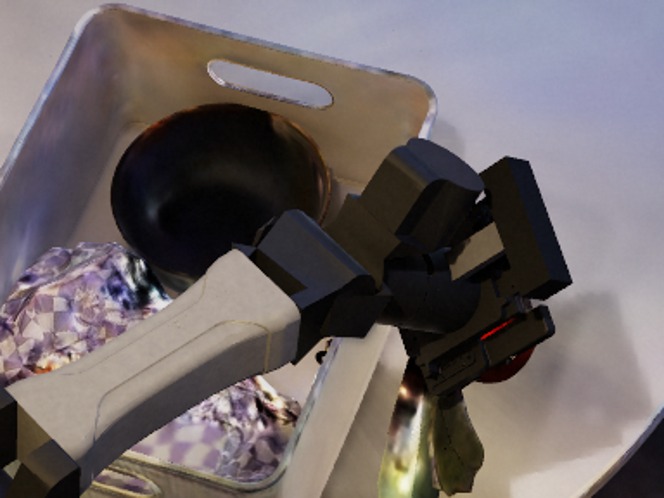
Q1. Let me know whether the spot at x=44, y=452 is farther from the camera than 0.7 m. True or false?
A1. true

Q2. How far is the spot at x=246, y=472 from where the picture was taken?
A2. 2.24 m

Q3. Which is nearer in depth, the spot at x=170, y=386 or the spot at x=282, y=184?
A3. the spot at x=170, y=386

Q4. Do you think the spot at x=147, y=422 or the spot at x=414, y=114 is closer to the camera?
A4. the spot at x=147, y=422

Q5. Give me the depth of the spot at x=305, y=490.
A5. 2.21 m

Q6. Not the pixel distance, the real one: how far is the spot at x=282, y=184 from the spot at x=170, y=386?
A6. 0.64 m

